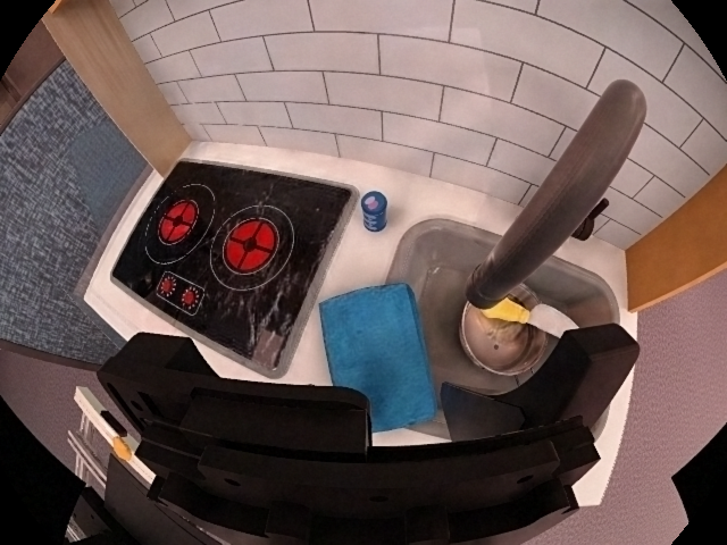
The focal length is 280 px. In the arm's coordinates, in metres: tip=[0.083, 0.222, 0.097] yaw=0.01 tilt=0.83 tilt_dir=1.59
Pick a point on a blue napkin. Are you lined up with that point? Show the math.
Blue napkin: pixel (373, 366)
Where the gripper would land, going straight down: (379, 388)
Offset right in the picture ~ -0.005 m
Offset up in the picture ~ 0.017 m
Picture right, in the arm's axes = (cos(yaw), sin(yaw)) = (cos(0.01), sin(0.01)) = (1.000, 0.010)
Picture up, in the arm's axes = (-sin(yaw), cos(yaw)) = (-0.010, 1.000)
Move = offset right * picture right + offset up * picture up = -0.005 * (1.000, 0.010) + 0.017 * (-0.010, 1.000) = (-0.005, 0.017) m
New position = tip + move = (0.083, 0.222) + (-0.005, 0.017) = (0.078, 0.239) m
Distance to move = sqrt((-0.005)**2 + 0.017**2) = 0.018 m
Lined up (within 0.02 m)? 0.018 < 0.02, so yes
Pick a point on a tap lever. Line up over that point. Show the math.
Tap lever: pixel (601, 206)
Where the gripper would land, going straight down: (379, 388)
Offset right in the picture ~ 0.189 m
Offset up in the picture ~ 0.120 m
Picture right, in the arm's axes = (cos(yaw), sin(yaw)) = (cos(0.01), sin(0.01)) = (1.000, 0.010)
Picture up, in the arm's axes = (-sin(yaw), cos(yaw)) = (-0.010, 1.000)
Move = offset right * picture right + offset up * picture up = 0.189 * (1.000, 0.010) + 0.120 * (-0.010, 1.000) = (0.188, 0.122) m
New position = tip + move = (0.083, 0.222) + (0.188, 0.122) = (0.271, 0.344) m
Distance to move = sqrt(0.188**2 + 0.122**2) = 0.224 m
Lined up before moving (within 0.02 m)? 0.224 >= 0.02, so no
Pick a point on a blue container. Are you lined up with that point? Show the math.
Blue container: pixel (372, 221)
Where the gripper would land, going straight down: (379, 388)
Offset right in the picture ~ -0.004 m
Offset up in the picture ~ 0.135 m
Picture right, in the arm's axes = (cos(yaw), sin(yaw)) = (cos(0.01), sin(0.01)) = (1.000, 0.010)
Picture up, in the arm's axes = (-sin(yaw), cos(yaw)) = (-0.010, 1.000)
Move = offset right * picture right + offset up * picture up = -0.004 * (1.000, 0.010) + 0.135 * (-0.010, 1.000) = (-0.005, 0.135) m
New position = tip + move = (0.083, 0.222) + (-0.005, 0.135) = (0.078, 0.357) m
Distance to move = sqrt((-0.005)**2 + 0.135**2) = 0.135 m
Lined up (within 0.02 m)? 0.135 >= 0.02, so no
